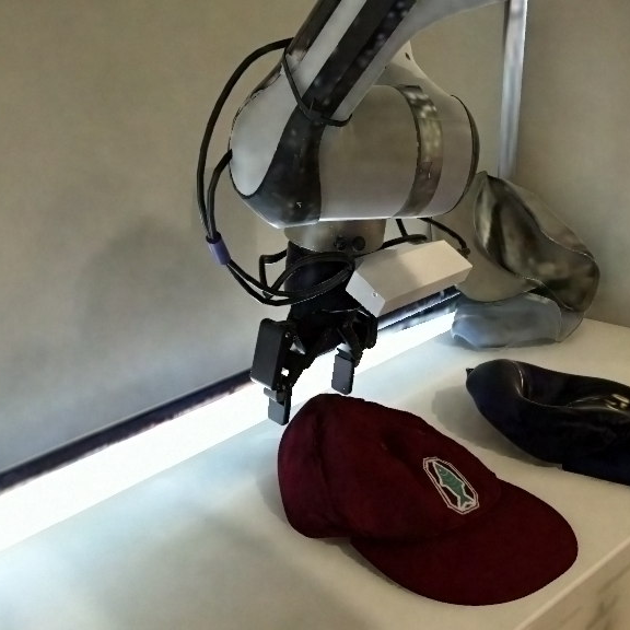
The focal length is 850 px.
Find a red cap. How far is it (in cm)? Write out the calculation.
Pixel: (396, 513)
Edges: (282, 435), (557, 577)
Span in pixels = sqrt((557 - 282)**2 + (577 - 435)**2) = 309 px
Actual span ~ 26.6 cm
Distance from the camera = focal length * actual span / span in pixels = 850 * 26.6 / 309 = 73.2 cm
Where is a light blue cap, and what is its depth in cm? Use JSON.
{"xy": [525, 315], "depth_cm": 110.8}
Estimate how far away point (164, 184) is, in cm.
79.4
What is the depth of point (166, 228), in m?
0.807
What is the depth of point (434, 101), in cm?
59.5
